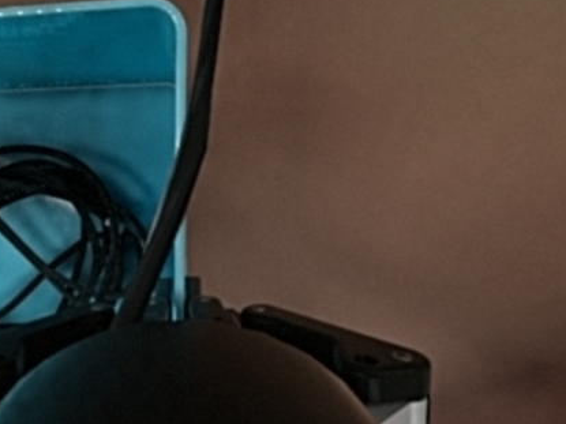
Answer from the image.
(1) Give the 3D distance separating the surface at <323, 326> and the surface at <143, 329>.
Solution: Straight-line distance, the surface at <323, 326> to the surface at <143, 329>: 8.5 centimeters.
(2) the depth at the surface at <323, 326>?
Solution: From the lens, the surface at <323, 326> is about 13.7 centimeters away.
(3) I'm checking: the surface at <42, 251> further than 60 centimeters from the camera? Write 1 for yes and 0 for no.
Solution: 0
(4) Farther one, the surface at <123, 331> or the surface at <161, 113>?
Solution: Checking the surface at <123, 331> against the surface at <161, 113>, the farther from the camera turns out to be the surface at <161, 113>.
(5) I'd like to know the distance between the surface at <161, 113> and the surface at <123, 331>.
Solution: The vector from the surface at <161, 113> to the surface at <123, 331> has a length of 20.5 centimeters.
(6) please estimate depth for the surface at <404, 393>
Solution: The surface at <404, 393> appears at a camera distance of 11.4 centimeters.
(7) If you measured straight from the surface at <293, 93> to the surface at <404, 393> with a ruler, what would you get?
Solution: The surface at <293, 93> and the surface at <404, 393> sit about 23.0 centimeters from each other.
